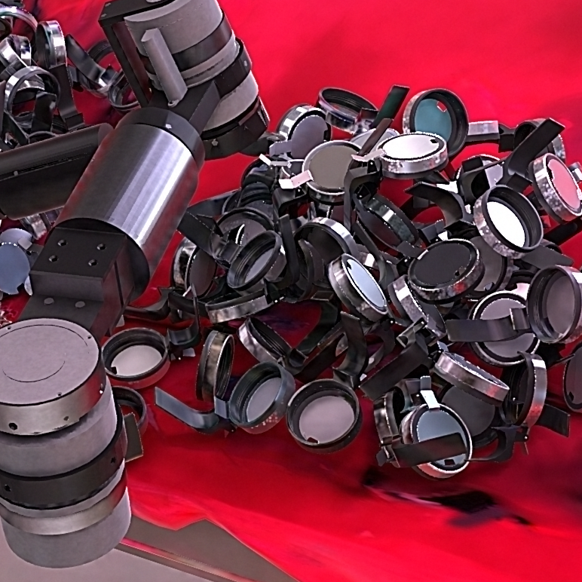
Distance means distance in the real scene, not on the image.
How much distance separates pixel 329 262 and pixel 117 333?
239mm

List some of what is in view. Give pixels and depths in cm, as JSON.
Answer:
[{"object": "white round disc", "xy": [139, 354], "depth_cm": 205.1}, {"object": "dark tabbed ring", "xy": [257, 390], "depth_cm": 195.2}]

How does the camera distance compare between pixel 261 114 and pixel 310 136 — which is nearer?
pixel 261 114

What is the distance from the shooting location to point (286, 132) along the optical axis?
2158mm

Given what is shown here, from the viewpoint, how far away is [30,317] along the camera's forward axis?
142.8cm

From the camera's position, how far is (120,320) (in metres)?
2.09

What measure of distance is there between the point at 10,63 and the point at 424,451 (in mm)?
799

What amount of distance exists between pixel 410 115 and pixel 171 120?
506 mm

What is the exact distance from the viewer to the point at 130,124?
156.2 cm

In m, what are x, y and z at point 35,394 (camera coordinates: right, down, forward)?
(-0.178, 0.072, 1.360)

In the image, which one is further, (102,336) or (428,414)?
(428,414)

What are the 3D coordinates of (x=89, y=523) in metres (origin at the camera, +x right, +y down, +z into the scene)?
(-0.147, 0.170, 1.429)

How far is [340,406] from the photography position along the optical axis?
189.7 centimetres

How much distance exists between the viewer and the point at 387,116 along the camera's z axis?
2.15 m

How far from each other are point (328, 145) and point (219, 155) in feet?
1.27

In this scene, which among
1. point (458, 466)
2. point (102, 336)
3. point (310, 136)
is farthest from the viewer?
point (310, 136)

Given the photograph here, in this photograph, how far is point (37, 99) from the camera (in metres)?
2.22

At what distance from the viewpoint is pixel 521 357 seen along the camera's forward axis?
1.88m
